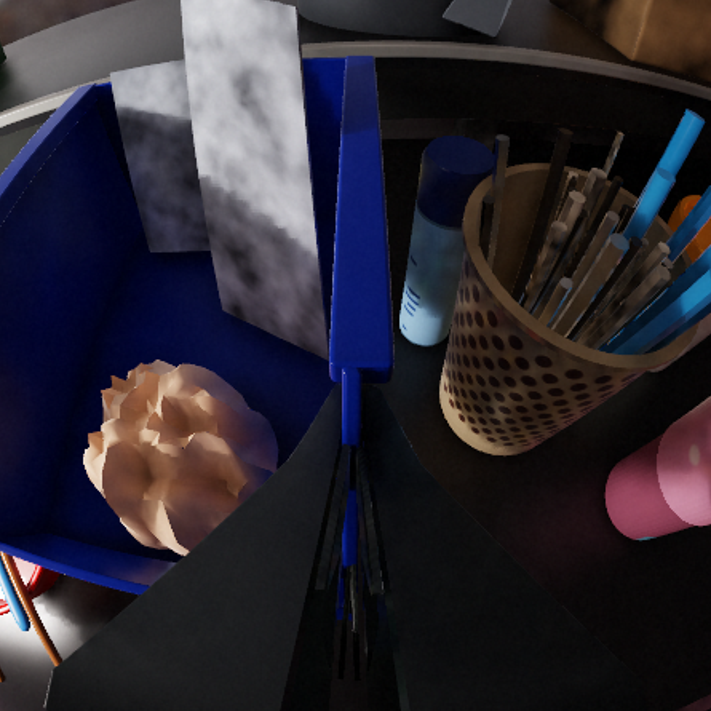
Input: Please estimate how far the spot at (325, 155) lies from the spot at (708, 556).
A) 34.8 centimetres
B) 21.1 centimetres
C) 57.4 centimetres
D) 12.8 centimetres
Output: A
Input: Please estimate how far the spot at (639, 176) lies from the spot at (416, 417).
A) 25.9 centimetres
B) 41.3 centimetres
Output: B
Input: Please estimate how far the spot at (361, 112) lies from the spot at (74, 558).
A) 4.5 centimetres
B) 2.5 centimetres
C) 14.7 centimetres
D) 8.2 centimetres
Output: C
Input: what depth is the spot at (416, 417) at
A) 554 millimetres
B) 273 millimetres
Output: B
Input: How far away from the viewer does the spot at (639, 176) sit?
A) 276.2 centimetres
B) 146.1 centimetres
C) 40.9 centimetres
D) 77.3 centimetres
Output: C
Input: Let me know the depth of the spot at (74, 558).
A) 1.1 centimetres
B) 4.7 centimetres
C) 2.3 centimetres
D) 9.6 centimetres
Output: D
